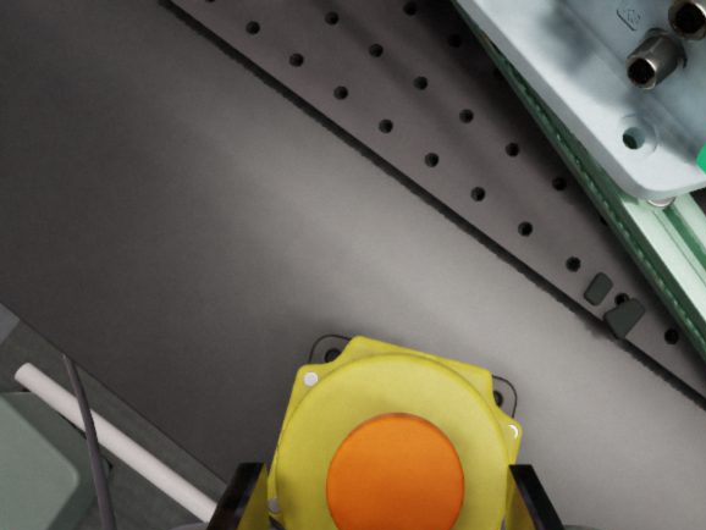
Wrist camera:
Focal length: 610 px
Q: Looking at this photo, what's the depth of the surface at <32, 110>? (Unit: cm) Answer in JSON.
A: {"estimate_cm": 28.1}
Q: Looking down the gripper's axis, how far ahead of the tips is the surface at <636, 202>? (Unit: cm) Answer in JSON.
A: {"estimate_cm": 7.5}
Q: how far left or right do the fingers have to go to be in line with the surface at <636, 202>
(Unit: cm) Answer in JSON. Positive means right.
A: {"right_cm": 9.8}
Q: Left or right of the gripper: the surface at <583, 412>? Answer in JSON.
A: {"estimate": "right"}
